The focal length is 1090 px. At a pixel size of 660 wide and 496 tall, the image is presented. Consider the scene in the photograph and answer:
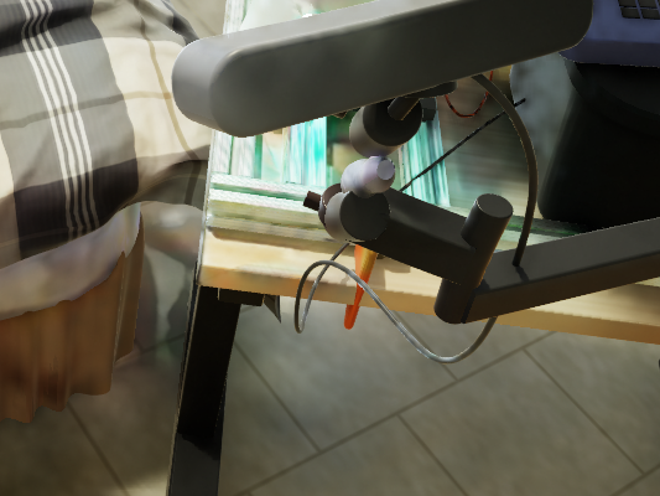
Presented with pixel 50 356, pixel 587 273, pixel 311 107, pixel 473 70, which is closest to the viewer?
pixel 311 107

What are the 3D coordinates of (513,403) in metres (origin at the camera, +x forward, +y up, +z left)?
(1.914, -0.272, -0.320)

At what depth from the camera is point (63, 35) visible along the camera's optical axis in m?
1.306

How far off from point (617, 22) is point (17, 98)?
2.209 feet

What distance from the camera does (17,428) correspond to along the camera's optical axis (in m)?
1.672

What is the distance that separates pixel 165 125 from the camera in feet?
4.433

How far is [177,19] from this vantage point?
1.476m

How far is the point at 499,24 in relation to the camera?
41.2 cm

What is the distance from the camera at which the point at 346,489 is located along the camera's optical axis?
1.720 meters

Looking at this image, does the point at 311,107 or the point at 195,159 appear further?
the point at 195,159

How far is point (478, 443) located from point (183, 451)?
1.723ft

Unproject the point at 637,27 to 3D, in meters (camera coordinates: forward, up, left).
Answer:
(1.005, 0.201, -0.281)

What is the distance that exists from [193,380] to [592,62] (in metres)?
0.763

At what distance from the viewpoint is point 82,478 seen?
64.43 inches

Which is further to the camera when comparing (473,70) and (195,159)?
(195,159)

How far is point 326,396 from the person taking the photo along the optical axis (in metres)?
1.840

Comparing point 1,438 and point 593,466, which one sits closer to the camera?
point 1,438

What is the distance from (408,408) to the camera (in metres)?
1.858

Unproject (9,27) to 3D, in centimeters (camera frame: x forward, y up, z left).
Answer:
(125.1, 25.4, 37.0)

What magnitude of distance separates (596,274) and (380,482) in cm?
127.3

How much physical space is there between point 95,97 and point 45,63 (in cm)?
7.0

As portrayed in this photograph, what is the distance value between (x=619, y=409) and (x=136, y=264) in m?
0.906

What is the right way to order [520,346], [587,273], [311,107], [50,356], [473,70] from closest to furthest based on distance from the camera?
[311,107], [473,70], [587,273], [50,356], [520,346]
